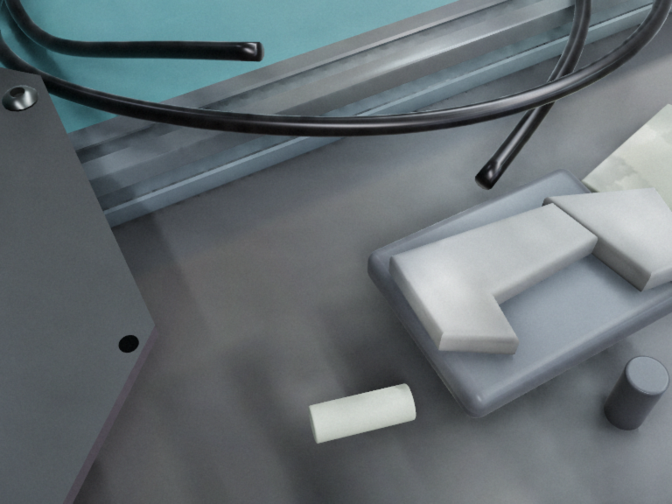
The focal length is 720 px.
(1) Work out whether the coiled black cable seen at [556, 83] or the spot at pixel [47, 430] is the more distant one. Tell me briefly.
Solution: It would be the coiled black cable seen at [556, 83].
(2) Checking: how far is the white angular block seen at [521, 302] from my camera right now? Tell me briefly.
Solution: Roughly 6.2 inches.
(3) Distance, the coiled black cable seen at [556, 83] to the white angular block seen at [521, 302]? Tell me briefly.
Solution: My estimate is 2.3 inches.
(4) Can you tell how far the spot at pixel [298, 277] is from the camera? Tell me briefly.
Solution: Its depth is about 7.3 inches.
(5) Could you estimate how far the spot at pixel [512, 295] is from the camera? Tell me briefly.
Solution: The camera is 6.2 inches from the spot at pixel [512, 295].
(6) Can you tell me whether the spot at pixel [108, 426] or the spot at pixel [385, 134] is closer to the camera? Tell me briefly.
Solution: The nearer one is the spot at pixel [108, 426].
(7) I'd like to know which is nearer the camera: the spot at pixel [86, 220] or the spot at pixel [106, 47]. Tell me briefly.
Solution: That's the spot at pixel [86, 220].
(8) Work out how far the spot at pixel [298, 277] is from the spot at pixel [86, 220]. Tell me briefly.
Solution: That's roughly 2.2 inches.
